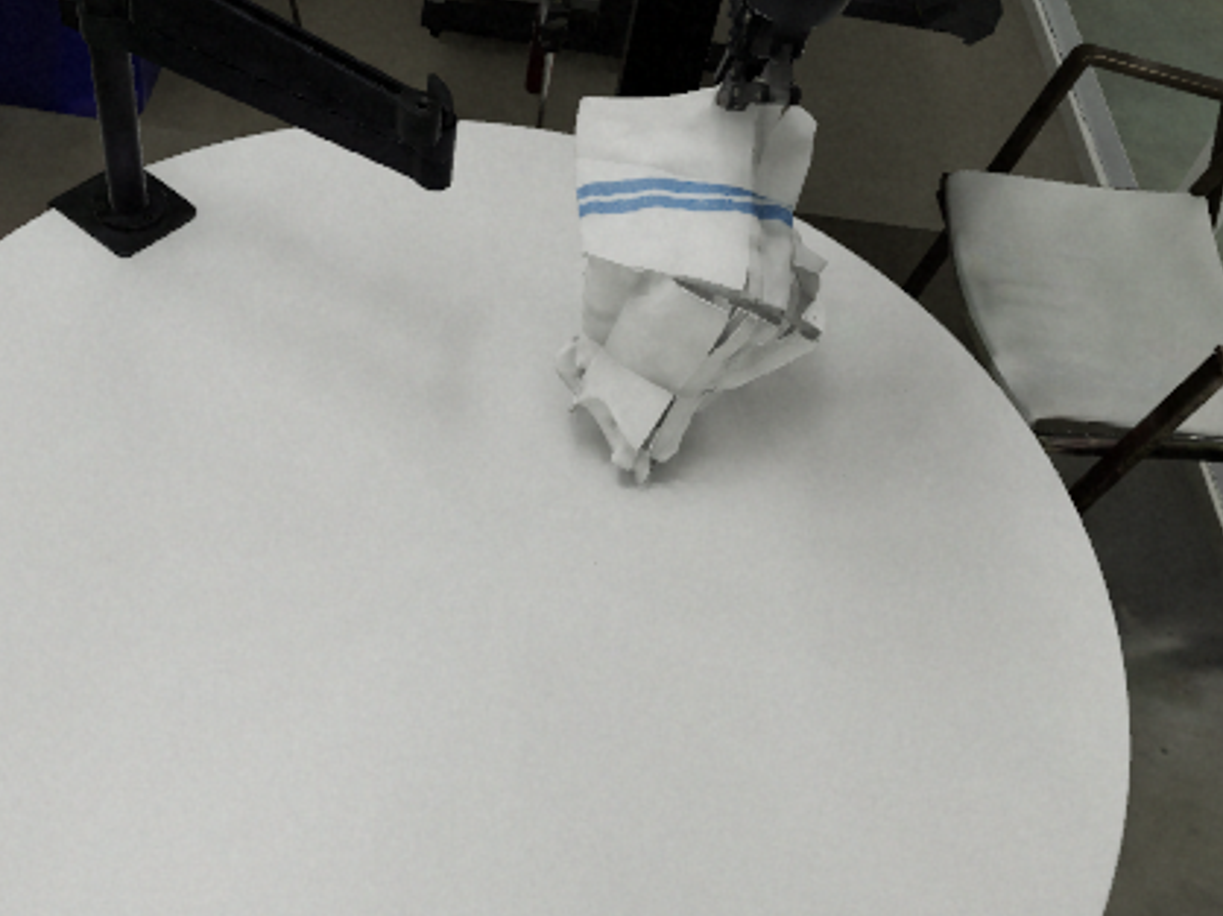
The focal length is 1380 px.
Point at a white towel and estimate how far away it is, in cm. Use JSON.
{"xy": [677, 250], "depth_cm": 91.1}
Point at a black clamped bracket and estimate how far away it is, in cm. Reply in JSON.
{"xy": [232, 59], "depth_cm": 91.2}
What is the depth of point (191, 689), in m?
0.84
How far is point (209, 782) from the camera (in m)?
0.80
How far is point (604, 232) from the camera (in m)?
0.92
